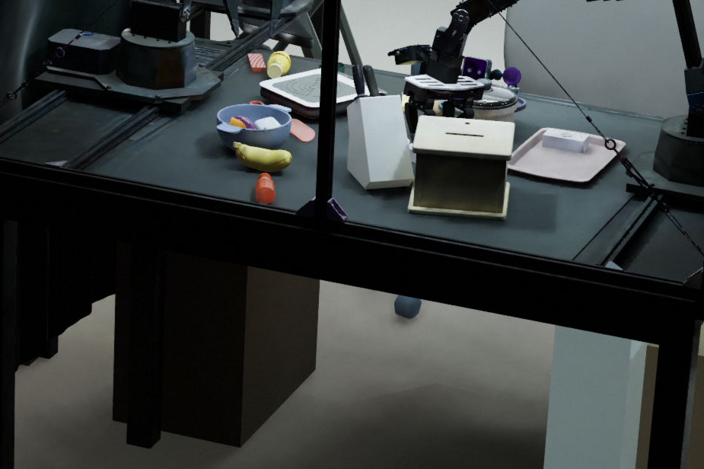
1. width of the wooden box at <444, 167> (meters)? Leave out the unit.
0.14
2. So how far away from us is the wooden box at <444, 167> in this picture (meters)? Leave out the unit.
4.43
